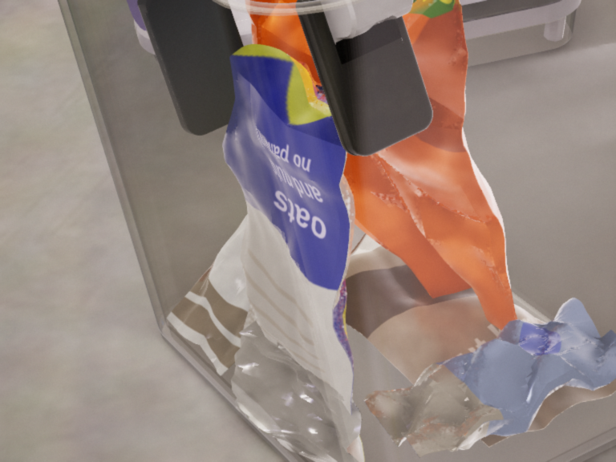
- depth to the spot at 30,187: 71.8 centimetres
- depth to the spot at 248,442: 57.6 centimetres
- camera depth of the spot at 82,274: 66.4 centimetres
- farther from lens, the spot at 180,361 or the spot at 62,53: The spot at 62,53
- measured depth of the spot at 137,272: 66.0 centimetres
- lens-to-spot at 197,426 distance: 58.7 centimetres
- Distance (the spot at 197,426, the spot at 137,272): 8.7 centimetres
